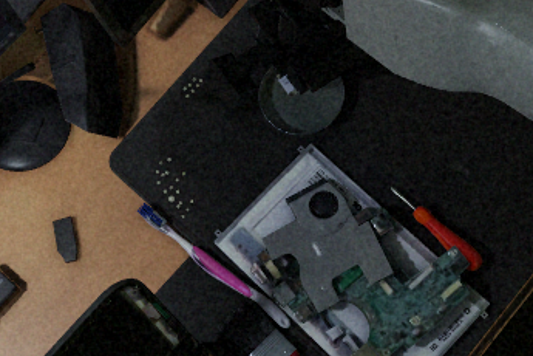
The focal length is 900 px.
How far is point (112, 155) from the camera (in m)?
0.956
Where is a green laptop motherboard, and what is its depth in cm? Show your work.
Pixel: (397, 302)
Opposite edges: (288, 198), (427, 332)
Apparent span = sqrt((427 - 288)^2 + (332 - 198)^2) = 193 px
Actual span ≈ 18.7 cm
Depth = focal length * actual span / apparent span = 900 * 18.7 / 193 = 87.2 cm
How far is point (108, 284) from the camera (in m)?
0.918
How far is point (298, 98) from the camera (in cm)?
95.6
